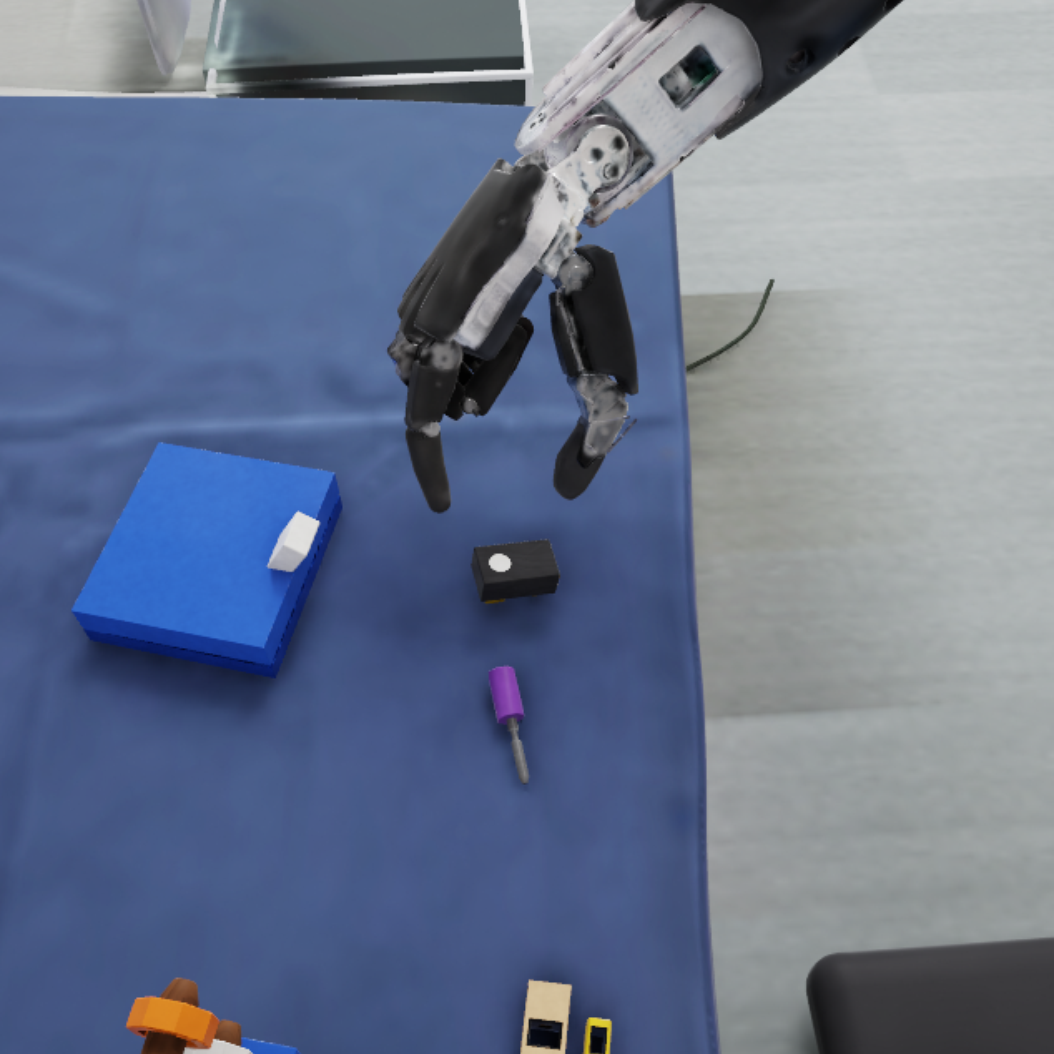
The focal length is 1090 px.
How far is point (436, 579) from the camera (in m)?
0.58
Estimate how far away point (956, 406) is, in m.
1.61
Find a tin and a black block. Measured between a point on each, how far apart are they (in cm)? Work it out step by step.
Tin: pixel (215, 600), depth ≈ 53.9 cm
Black block: pixel (502, 576), depth ≈ 54.6 cm
Gap in the image plane ≈ 14.2 cm
Depth gap = 54.6 - 53.9 = 0.7 cm
Total distance = √(gap in the image plane² + depth gap²) = √(14.2² + 0.7²) = 14.2 cm
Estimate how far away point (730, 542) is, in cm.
148.3
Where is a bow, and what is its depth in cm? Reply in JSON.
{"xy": [554, 1003], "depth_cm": 45.5}
